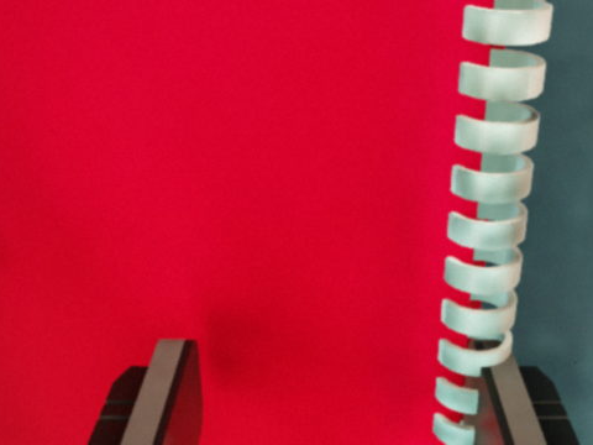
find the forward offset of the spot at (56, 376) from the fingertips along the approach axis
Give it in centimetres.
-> 2.5 centimetres
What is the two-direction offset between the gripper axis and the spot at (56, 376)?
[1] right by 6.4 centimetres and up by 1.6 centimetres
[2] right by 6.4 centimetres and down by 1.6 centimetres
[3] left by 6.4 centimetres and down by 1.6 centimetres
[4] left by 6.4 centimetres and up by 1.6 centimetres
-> [3]
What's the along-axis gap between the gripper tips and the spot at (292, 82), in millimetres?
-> 6 millimetres
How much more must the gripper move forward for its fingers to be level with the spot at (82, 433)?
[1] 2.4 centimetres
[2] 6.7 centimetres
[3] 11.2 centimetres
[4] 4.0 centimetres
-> [1]
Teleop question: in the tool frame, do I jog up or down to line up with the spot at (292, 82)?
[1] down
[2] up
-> [2]
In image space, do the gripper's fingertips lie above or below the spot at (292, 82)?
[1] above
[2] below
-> [2]
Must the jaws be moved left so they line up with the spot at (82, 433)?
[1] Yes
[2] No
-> [1]
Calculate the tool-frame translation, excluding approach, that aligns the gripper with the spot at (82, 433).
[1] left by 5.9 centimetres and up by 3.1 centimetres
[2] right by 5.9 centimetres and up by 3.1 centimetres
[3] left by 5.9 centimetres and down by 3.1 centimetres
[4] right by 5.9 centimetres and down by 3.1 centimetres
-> [3]
